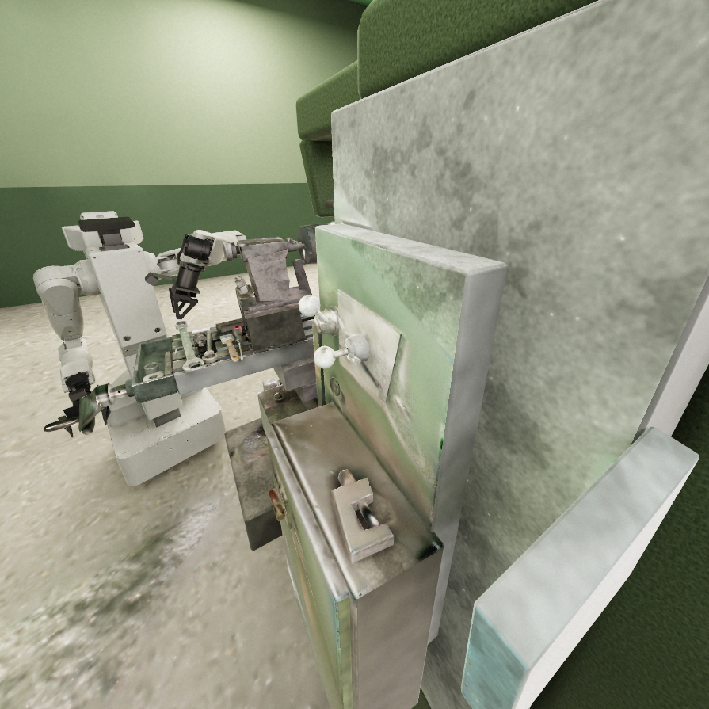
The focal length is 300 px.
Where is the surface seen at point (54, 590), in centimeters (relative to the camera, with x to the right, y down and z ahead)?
(-116.6, 84.2, 136.5)

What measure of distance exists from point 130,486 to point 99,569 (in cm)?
34.2

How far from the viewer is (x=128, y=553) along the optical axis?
1468 millimetres

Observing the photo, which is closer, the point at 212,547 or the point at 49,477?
the point at 212,547

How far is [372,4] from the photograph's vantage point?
381mm

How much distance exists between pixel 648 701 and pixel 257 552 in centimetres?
130.6

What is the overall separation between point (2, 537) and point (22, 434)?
79.0 centimetres

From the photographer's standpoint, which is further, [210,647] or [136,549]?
[136,549]

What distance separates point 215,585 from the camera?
4.503 feet

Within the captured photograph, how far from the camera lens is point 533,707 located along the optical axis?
74.1 cm

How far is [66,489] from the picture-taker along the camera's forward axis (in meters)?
1.714

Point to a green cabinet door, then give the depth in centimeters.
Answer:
[324,621], 57.8 centimeters

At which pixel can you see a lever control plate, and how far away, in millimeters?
(375, 370), 494 millimeters

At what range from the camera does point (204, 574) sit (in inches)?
55.23

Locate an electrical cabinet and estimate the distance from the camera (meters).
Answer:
[379, 655], 0.559 meters

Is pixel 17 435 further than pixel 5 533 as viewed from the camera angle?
Yes

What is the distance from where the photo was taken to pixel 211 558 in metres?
1.449

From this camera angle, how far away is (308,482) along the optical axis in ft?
1.871

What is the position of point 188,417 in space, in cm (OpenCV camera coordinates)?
(-93.3, 26.9, 177.7)

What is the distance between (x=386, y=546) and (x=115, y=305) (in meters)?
1.415
